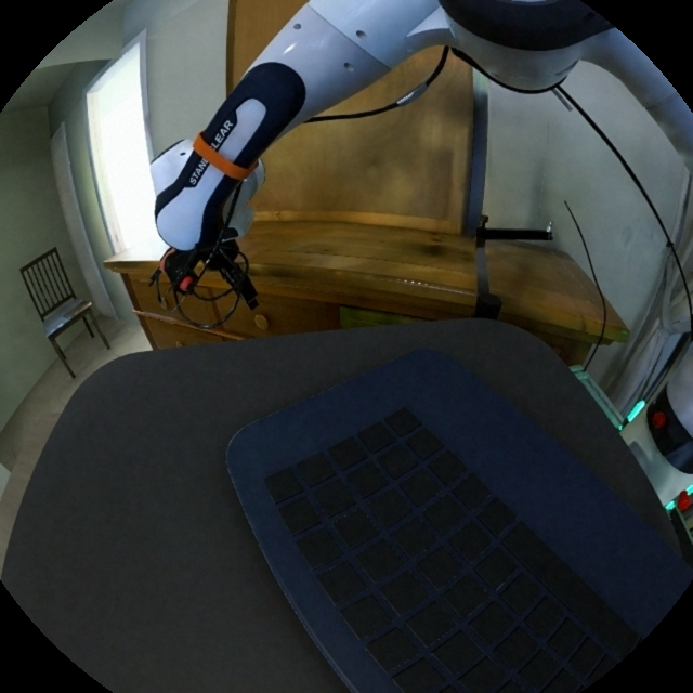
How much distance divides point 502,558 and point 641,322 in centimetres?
126.6

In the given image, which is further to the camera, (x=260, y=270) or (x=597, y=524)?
(x=260, y=270)

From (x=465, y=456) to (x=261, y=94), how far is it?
29.3 centimetres

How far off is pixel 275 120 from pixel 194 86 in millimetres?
1269

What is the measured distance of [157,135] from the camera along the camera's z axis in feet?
3.143

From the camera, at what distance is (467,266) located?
0.581 m

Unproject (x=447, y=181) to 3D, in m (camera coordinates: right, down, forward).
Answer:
(0.292, -0.476, 0.701)

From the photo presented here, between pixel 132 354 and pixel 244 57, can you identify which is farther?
pixel 244 57

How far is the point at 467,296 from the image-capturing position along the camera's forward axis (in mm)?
498

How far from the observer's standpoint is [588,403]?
18.4cm

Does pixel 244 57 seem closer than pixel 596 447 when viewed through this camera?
No

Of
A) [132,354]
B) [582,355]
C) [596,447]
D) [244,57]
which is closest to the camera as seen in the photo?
[596,447]

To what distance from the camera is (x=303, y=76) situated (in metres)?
0.159

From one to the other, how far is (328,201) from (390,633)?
0.993 meters

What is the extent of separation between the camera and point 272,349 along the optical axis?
0.850 feet

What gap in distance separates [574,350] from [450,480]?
0.602 m

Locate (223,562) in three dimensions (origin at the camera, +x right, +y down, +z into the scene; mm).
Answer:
(-66, 115, 114)

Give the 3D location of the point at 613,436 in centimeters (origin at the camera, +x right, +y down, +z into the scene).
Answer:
(21.6, 7.3, 15.3)

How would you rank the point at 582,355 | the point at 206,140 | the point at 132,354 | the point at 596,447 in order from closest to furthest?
the point at 596,447 → the point at 206,140 → the point at 132,354 → the point at 582,355

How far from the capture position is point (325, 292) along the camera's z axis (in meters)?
0.673

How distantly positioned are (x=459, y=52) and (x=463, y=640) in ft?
1.414

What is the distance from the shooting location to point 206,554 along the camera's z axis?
0.116m

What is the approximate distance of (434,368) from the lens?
196 mm
